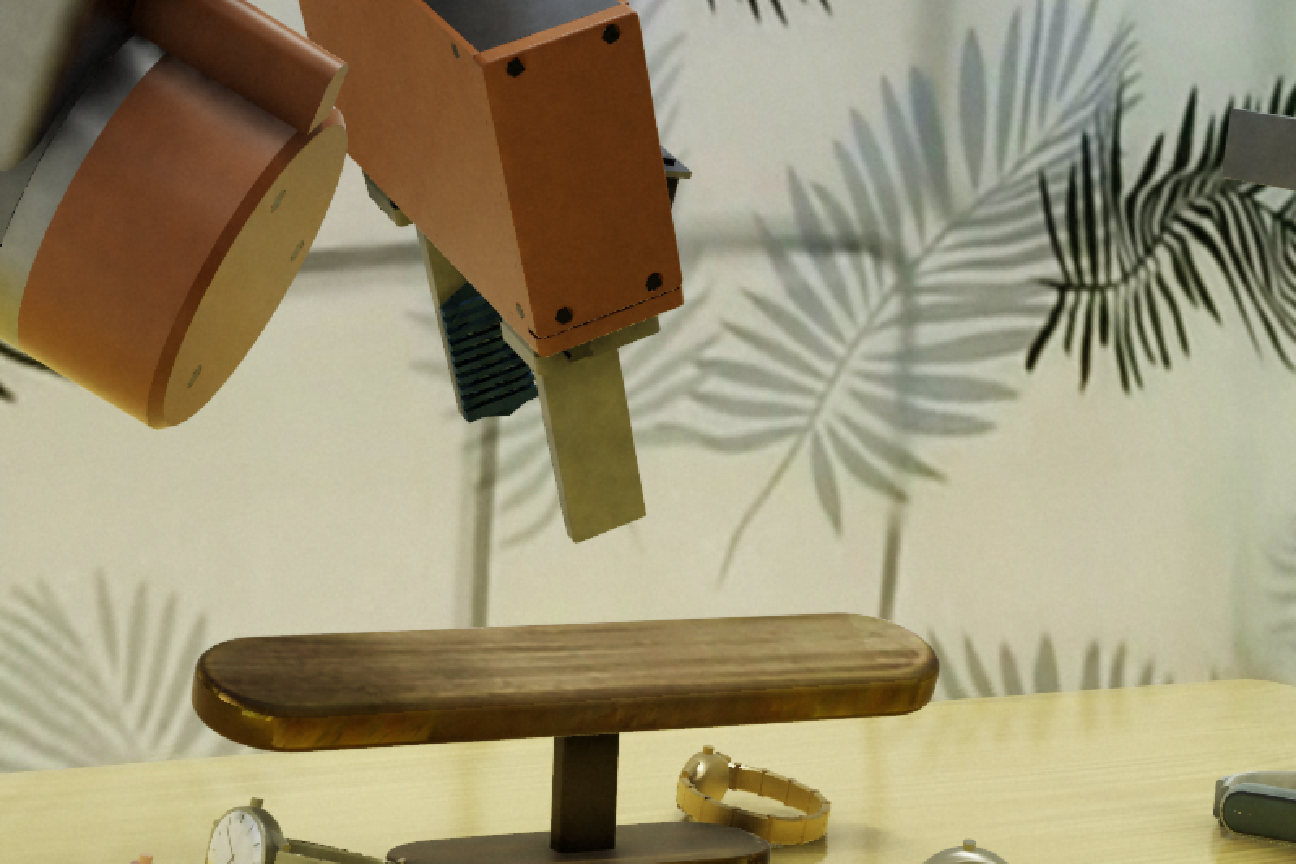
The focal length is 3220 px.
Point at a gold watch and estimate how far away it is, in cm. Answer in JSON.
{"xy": [697, 794], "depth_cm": 109.6}
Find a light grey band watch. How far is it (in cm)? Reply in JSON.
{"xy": [1290, 801], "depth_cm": 112.1}
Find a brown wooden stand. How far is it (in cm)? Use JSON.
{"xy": [401, 687], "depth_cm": 98.2}
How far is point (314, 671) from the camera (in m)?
0.979
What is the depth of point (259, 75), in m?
0.521
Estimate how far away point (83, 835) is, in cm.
104.7
